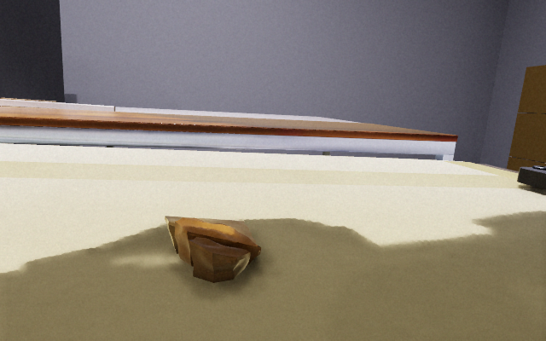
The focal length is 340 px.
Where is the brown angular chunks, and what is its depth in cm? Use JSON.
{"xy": [228, 249], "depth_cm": 8.8}
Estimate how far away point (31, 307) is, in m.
0.072
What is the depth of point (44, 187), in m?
0.163
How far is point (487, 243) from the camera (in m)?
0.126
